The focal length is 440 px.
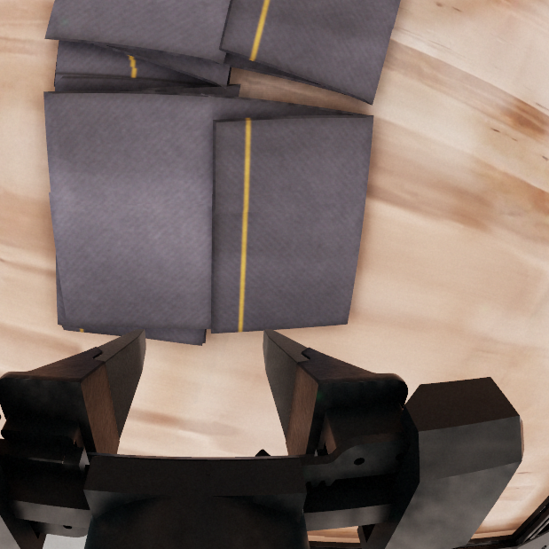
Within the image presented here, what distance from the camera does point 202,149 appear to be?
20.3 cm

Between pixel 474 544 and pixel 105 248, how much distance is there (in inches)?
20.27

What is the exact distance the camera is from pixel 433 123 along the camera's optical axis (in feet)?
0.740

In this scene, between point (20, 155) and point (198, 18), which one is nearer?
point (198, 18)

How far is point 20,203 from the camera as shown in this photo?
0.719 feet

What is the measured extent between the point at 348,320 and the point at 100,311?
5.80 inches

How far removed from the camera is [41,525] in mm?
110

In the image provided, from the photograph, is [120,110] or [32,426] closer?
[32,426]

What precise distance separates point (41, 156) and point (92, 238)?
0.057 m

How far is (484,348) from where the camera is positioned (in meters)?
0.295

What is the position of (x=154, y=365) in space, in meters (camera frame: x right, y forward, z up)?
(-0.077, 0.273, -0.060)

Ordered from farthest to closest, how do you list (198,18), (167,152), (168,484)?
(167,152) > (198,18) > (168,484)

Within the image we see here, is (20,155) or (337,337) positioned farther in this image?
(337,337)

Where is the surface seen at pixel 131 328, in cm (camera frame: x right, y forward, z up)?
(-8.3, 24.4, -3.2)

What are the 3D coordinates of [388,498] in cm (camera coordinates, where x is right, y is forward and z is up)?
(3.4, 11.0, -6.3)

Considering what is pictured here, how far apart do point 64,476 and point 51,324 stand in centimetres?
17.1

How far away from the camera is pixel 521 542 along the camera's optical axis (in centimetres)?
41.6

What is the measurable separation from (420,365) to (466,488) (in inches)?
7.84

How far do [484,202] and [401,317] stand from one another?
90 mm

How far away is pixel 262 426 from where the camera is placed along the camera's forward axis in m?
0.303

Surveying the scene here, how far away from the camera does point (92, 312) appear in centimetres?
23.3

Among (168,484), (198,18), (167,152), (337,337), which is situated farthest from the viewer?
(337,337)

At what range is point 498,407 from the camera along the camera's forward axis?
0.357 feet
